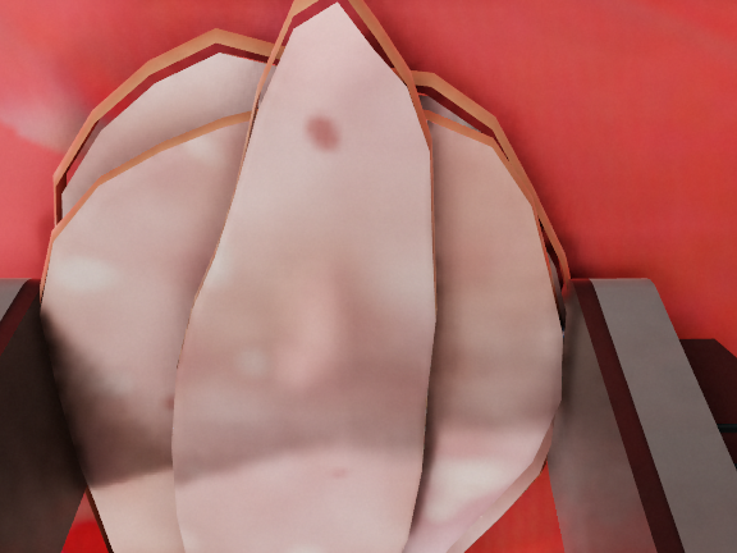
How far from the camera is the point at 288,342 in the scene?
75mm

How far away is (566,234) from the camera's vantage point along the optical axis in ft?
0.287

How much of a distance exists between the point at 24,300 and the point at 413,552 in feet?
0.141

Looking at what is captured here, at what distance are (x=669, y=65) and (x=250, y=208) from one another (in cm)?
3.7

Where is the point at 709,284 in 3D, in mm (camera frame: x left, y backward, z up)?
(-33, -90, -1)

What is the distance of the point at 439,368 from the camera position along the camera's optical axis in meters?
0.080

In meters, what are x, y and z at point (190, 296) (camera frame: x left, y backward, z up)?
(0.014, -0.076, -0.002)

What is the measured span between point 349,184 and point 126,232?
19 mm

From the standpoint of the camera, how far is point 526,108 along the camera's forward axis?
0.081m

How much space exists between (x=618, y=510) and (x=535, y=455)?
22mm

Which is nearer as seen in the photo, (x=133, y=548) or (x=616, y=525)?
(x=616, y=525)

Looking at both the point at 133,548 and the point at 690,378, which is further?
the point at 133,548

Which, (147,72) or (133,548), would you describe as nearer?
(147,72)

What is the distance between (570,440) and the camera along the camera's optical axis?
0.079 m

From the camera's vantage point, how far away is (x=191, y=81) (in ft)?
0.230

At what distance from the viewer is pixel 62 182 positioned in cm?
7.7

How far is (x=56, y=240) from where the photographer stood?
74 millimetres
